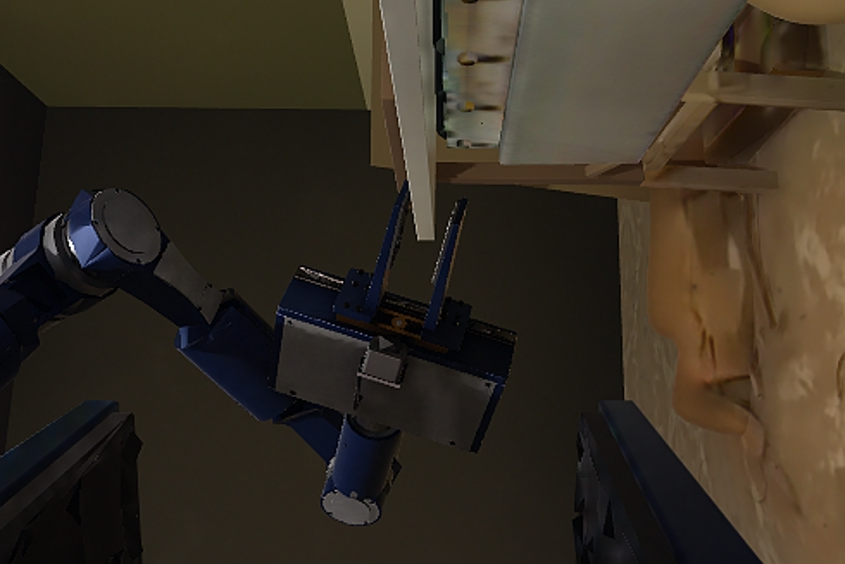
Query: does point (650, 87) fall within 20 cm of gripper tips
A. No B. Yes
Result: A
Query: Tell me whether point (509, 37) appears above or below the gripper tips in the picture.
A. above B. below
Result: A
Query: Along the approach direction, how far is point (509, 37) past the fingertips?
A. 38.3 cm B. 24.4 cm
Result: B
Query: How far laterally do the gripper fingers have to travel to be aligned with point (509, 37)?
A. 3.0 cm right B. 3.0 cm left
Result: A
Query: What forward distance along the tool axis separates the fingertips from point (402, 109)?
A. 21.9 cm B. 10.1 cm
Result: A
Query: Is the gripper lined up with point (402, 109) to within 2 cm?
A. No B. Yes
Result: A
